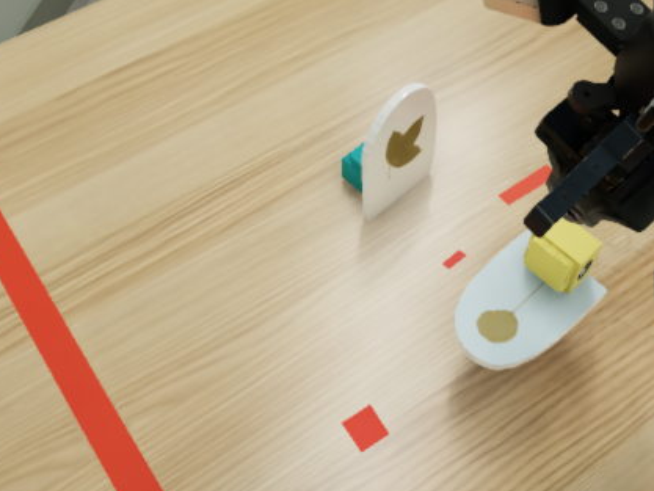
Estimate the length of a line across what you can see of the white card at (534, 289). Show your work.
Actual size ≈ 9.2 cm
Edges: (465, 354), (593, 236)
Size in the image = √((593 - 465)² + (354 - 236)²) = 174 px
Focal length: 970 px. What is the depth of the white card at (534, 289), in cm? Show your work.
Distance from the camera = focal length · actual size / size in the image = 970 · 9.2 / 174 = 51.3 cm
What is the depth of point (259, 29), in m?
0.723
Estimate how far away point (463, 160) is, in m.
0.644
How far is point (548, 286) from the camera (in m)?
0.533
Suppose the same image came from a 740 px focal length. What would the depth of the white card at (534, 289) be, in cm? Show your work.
Distance from the camera = focal length · actual size / size in the image = 740 · 9.2 / 174 = 39.1 cm
